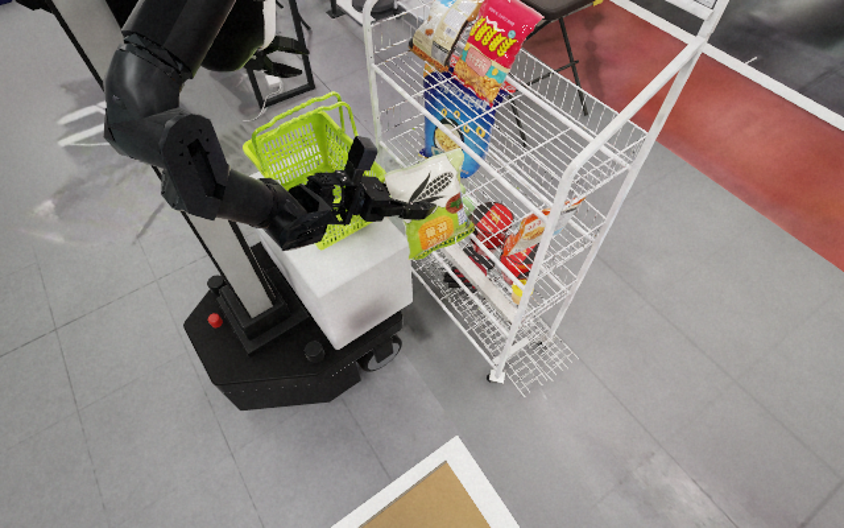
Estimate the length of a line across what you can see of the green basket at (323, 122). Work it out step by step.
Real size ≈ 28.1 cm
Opposite edges: (257, 167), (354, 121)
Size in pixels = √((354 − 257)² + (167 − 121)²) = 107 px
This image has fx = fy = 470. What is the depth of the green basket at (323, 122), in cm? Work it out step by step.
Depth = focal length × real size ÷ size in pixels = 470 × 28.1 ÷ 107 = 123.4 cm
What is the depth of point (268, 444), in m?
1.605
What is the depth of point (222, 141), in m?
2.450
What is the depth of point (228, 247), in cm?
117.0
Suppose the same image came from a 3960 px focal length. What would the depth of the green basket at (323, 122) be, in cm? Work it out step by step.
Depth = focal length × real size ÷ size in pixels = 3960 × 28.1 ÷ 107 = 1040.0 cm
